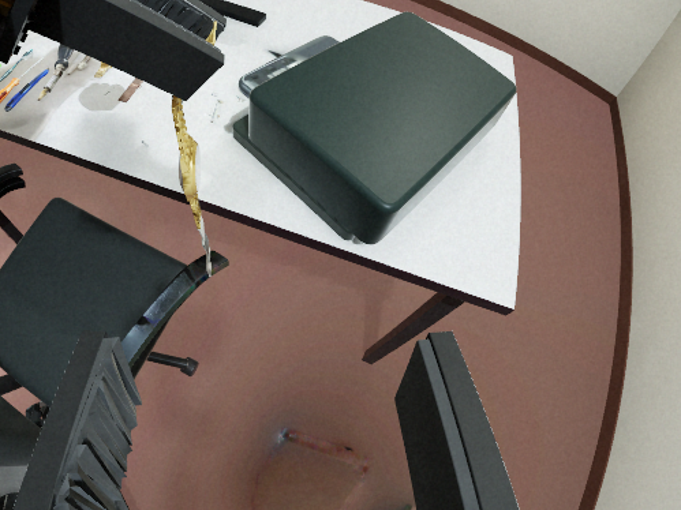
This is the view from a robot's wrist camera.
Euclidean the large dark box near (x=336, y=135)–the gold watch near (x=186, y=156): 33.8 cm
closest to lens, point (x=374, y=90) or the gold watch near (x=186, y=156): the gold watch near (x=186, y=156)
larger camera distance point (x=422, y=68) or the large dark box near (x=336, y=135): point (x=422, y=68)
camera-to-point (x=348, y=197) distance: 53.3 cm
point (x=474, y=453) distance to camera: 7.5 cm
